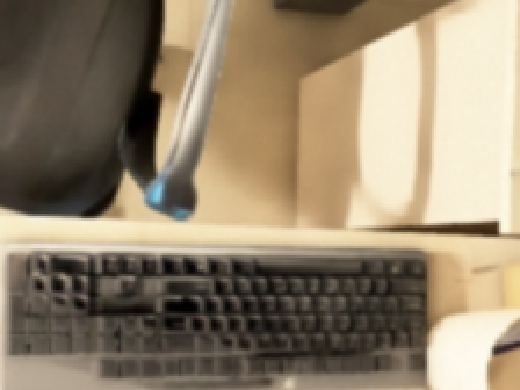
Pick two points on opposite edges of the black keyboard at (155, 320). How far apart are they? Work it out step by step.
Real size: about 43.8 cm
Opposite edges: (0, 320), (426, 320)
Size in pixels = 426 - 0 = 426 px
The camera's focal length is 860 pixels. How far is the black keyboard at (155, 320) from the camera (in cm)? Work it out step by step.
Distance = focal length * real size / size in pixels = 860 * 43.8 / 426 = 88.4 cm
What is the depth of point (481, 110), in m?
1.054
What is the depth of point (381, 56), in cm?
131.0
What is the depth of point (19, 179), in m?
1.087
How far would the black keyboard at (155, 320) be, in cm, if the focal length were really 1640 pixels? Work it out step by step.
Distance = focal length * real size / size in pixels = 1640 * 43.8 / 426 = 168.6 cm
